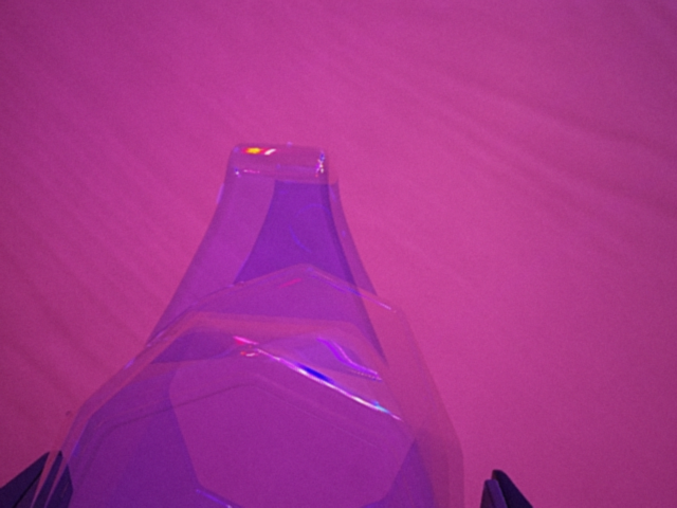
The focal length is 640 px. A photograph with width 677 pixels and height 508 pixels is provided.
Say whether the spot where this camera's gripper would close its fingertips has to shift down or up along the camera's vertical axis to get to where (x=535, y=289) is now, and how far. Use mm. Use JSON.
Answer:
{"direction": "up", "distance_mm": 26}

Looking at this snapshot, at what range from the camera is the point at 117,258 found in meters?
0.223

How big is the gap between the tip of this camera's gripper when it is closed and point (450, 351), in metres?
0.123

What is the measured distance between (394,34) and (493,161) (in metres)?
0.055

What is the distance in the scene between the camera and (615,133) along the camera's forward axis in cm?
21.7

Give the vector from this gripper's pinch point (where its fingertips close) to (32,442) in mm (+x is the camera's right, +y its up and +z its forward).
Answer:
(-93, -27, 117)

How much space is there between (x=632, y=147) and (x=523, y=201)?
41mm

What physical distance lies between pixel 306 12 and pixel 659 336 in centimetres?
16.2

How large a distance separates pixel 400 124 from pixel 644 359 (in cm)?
11.4

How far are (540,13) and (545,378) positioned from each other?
0.406 ft

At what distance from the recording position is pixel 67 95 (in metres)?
0.224

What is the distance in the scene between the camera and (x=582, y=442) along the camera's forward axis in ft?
0.711

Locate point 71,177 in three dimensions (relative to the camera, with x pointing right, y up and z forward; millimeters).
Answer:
(-93, 27, 224)

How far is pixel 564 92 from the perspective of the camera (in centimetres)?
21.8

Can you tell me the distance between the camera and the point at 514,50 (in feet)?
0.717

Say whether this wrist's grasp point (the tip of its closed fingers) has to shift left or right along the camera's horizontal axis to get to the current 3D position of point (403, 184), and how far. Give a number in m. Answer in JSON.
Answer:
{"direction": "right", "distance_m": 0.036}

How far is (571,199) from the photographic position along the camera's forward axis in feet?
0.713

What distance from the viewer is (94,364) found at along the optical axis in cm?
22.3

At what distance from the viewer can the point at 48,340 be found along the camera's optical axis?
22.4 centimetres

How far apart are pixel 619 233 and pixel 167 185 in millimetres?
155

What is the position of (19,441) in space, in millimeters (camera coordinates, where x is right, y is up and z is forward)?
(-111, -65, 224)

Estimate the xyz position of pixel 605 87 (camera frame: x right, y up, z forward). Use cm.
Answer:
(9.0, 5.6, 21.7)
